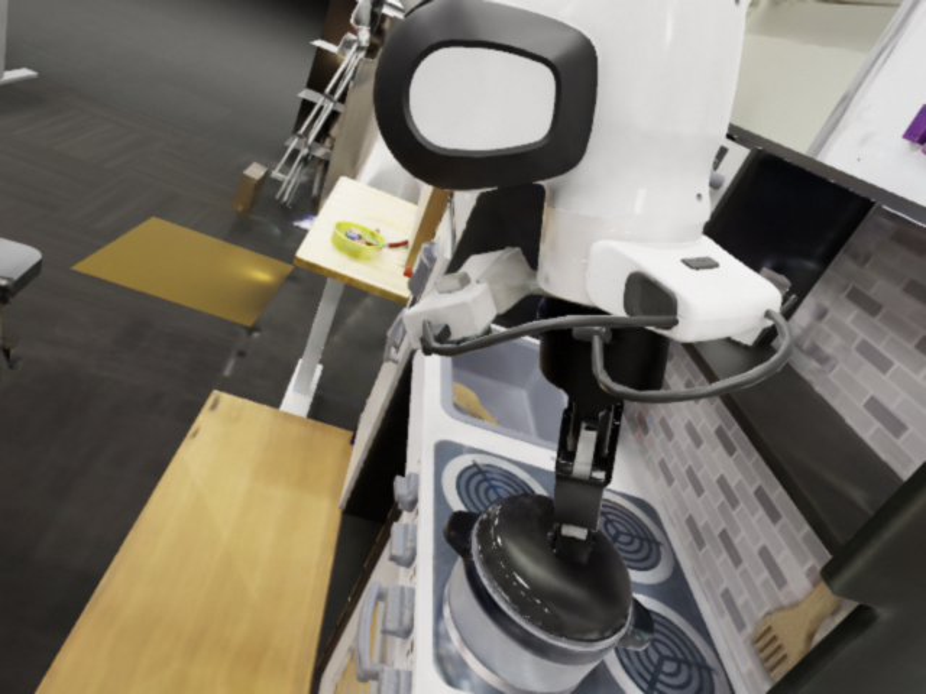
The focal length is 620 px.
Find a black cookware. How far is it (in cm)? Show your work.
Position in the image: (517, 535)
Edges: (480, 520), (627, 615)
Size in pixels = sqrt((627 - 480)**2 + (615 - 520)**2) = 175 px
Physical size ~ 11.4 cm
Depth = focal length * physical size / size in pixels = 620 * 11.4 / 175 = 40.4 cm
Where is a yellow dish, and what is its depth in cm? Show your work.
Position in the image: (352, 247)
Edges: (332, 233), (381, 249)
Size in pixels = sqrt((381 - 332)**2 + (249 - 233)**2) = 52 px
Physical size ~ 10.9 cm
Depth = focal length * physical size / size in pixels = 620 * 10.9 / 52 = 130.0 cm
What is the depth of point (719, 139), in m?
0.302
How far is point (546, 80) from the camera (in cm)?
27.7
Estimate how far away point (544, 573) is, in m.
0.400
